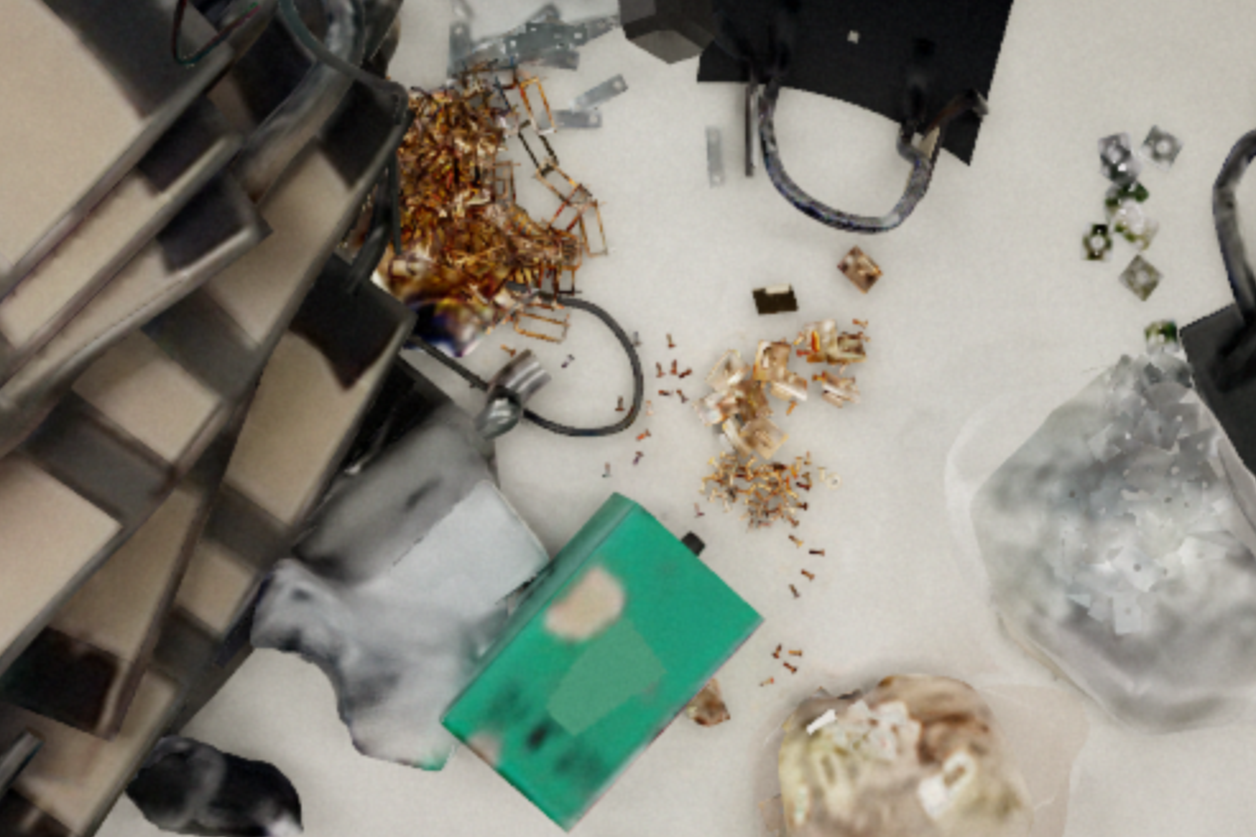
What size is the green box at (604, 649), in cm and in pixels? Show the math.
Real size ≈ 17.6 cm
Opposite edges: (494, 770), (703, 541)
Apparent size = sqrt((703 - 494)^2 + (770 - 541)^2) = 310 px
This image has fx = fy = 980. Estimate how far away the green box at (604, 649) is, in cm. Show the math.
Depth = focal length * real size / apparent size = 980 * 17.6 / 310 = 55.6 cm
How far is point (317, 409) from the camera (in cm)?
53.7
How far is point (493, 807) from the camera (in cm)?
62.4
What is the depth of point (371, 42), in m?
0.484
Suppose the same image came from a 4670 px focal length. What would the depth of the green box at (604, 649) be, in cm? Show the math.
Depth = focal length * real size / apparent size = 4670 * 17.6 / 310 = 265.1 cm
